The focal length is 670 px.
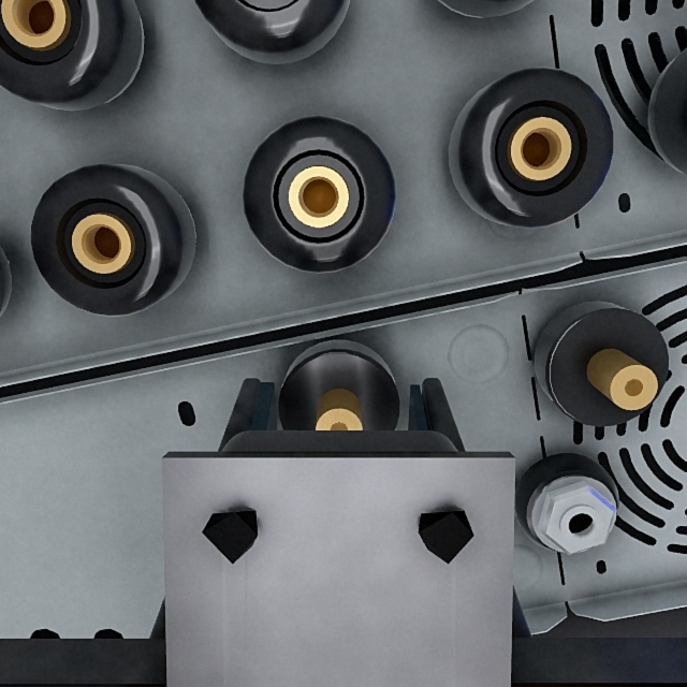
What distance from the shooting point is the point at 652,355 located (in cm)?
17.2

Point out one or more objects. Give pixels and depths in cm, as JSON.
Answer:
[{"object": "black cylinder", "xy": [534, 121], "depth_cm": 13.1}]

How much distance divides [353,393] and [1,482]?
0.110 metres

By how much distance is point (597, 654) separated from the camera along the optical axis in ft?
0.263

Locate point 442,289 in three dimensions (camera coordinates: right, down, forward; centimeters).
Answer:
(2.5, -1.3, 16.6)

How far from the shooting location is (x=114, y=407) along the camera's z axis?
0.192 metres

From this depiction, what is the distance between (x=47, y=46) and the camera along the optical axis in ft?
0.418

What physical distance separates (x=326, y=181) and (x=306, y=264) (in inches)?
0.70

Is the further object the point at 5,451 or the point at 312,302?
the point at 5,451

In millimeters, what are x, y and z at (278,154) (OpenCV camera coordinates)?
(-13, -37, 132)

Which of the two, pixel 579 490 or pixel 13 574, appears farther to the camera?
pixel 13 574

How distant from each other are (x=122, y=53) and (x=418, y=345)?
10.3 cm

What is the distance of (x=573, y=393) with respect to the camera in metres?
0.174

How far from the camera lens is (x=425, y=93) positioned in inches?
6.29

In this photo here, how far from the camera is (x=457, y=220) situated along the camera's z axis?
0.167 metres

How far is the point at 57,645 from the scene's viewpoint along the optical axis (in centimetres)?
8.1

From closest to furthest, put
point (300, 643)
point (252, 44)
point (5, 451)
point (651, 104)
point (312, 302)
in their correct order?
point (300, 643) → point (252, 44) → point (651, 104) → point (312, 302) → point (5, 451)

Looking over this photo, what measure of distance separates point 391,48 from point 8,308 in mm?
115
